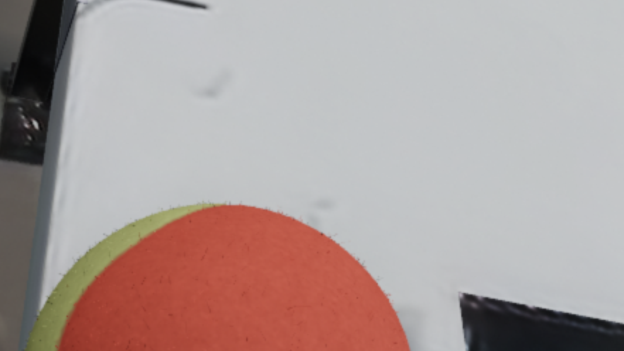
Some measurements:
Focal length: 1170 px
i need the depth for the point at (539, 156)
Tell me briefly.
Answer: I'd estimate 31 centimeters.
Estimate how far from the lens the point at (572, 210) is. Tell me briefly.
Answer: Depth: 31 centimeters.
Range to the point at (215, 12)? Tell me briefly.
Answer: The camera is 30 centimeters from the point at (215, 12).
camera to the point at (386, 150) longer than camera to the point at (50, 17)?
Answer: No
